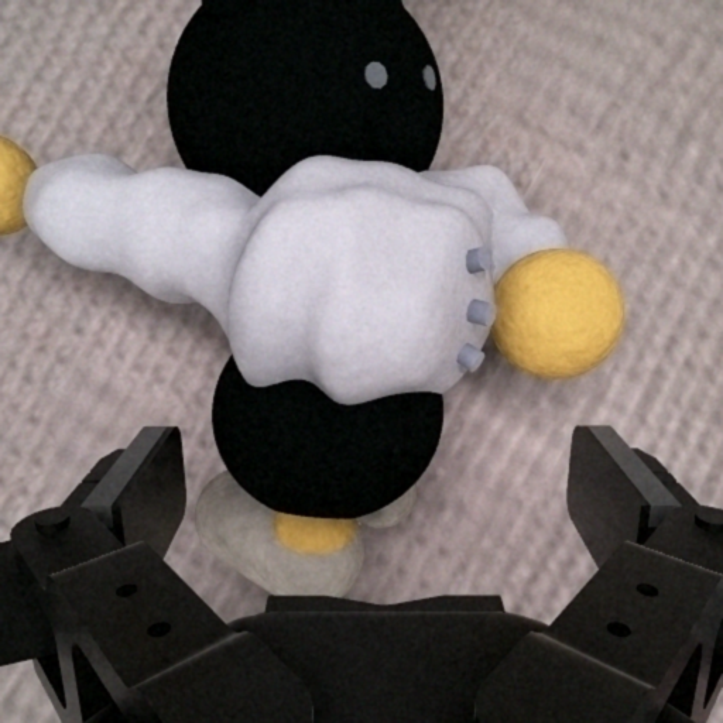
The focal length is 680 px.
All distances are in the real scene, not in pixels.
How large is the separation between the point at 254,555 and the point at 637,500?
93mm

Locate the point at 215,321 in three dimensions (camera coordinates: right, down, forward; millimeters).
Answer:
(-48, -13, 221)

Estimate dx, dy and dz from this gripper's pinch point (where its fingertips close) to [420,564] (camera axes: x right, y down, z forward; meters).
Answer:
(0.015, 0.044, 0.062)

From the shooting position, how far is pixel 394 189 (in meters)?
0.15

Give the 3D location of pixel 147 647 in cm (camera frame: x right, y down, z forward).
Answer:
(-2.2, 3.0, 7.1)

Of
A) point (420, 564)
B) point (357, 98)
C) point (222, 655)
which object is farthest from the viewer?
point (420, 564)

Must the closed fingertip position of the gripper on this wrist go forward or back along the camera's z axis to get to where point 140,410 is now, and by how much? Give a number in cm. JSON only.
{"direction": "forward", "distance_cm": 6.3}

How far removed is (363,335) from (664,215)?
140 mm

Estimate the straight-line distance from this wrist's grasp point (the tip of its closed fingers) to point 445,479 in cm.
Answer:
7.0

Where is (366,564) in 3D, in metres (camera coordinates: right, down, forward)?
(0.002, 0.065, 0.217)

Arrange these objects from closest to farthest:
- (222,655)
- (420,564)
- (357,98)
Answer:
(222,655), (357,98), (420,564)

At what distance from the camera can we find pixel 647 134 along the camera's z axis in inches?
8.96

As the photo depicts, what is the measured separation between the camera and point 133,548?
89 millimetres

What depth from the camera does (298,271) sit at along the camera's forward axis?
139 millimetres

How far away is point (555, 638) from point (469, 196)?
0.12m

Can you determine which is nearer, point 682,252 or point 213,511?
point 213,511

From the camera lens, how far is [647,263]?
22.4cm

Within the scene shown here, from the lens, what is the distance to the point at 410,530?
0.714ft

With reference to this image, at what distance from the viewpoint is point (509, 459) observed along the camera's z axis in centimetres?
21.9

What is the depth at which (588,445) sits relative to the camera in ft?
0.45

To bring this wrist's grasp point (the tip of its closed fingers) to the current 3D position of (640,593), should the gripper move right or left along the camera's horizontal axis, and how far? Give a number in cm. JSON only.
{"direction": "right", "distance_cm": 2.9}

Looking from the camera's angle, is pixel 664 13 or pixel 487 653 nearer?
pixel 487 653

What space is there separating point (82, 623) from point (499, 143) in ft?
0.65

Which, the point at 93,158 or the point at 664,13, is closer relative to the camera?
the point at 93,158

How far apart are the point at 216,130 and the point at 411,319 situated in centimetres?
6.8

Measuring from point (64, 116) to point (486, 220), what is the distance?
14.7 centimetres

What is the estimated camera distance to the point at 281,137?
157 millimetres
